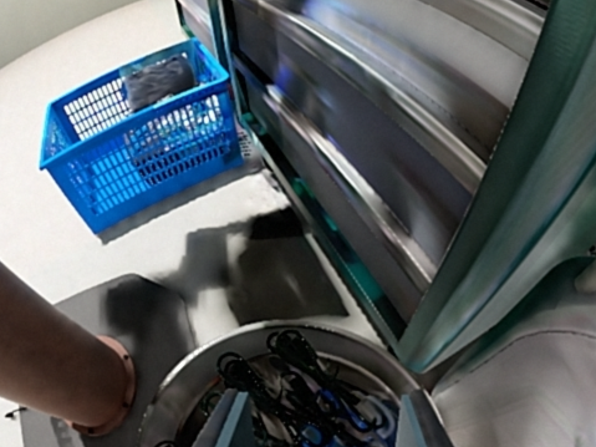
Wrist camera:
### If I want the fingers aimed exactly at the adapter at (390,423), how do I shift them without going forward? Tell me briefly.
Roughly 2.1 inches to the right and 5.0 inches down.

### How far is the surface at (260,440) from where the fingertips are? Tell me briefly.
I estimate 9.3 inches.

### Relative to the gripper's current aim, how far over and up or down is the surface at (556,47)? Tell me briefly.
4.1 inches to the right and 5.5 inches up, roughly.

